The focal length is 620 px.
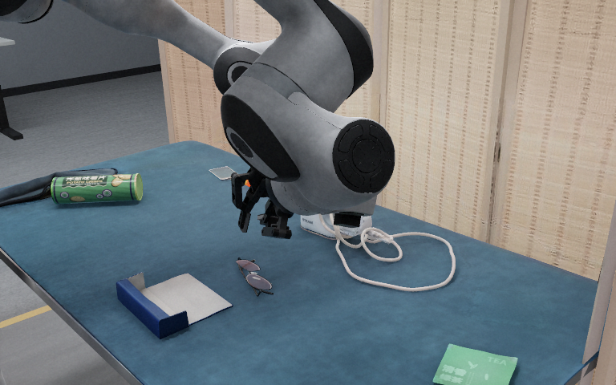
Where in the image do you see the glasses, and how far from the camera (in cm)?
(257, 283), 109.3 cm

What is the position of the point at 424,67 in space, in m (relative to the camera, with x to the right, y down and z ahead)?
(0.304, -0.325, 1.627)

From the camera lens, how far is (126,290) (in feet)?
3.432

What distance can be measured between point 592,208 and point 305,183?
3.072 ft

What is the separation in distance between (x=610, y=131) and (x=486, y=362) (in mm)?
650

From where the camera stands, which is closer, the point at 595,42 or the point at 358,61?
the point at 358,61

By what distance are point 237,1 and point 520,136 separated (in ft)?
3.075

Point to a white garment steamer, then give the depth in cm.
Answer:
[337,229], 117.8 cm

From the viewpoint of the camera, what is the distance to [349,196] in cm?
58.8

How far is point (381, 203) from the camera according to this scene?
192.6 cm

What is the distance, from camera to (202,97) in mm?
2307

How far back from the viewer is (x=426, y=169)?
1.692 m

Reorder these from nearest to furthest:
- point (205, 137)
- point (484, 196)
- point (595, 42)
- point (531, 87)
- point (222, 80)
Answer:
point (222, 80), point (595, 42), point (531, 87), point (484, 196), point (205, 137)

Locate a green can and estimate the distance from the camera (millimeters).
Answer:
(78,185), 1472 millimeters

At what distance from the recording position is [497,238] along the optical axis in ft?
4.930

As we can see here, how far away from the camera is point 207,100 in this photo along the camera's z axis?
230.1 cm

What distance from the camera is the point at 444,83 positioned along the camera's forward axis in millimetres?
1566

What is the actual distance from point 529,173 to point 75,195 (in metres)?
1.051

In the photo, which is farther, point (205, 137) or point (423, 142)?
point (205, 137)

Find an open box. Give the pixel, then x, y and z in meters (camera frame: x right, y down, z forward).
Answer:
(186, 304), at (-0.206, 0.190, 1.058)

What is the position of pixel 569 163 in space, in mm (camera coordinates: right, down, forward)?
(562, -63, 1341)
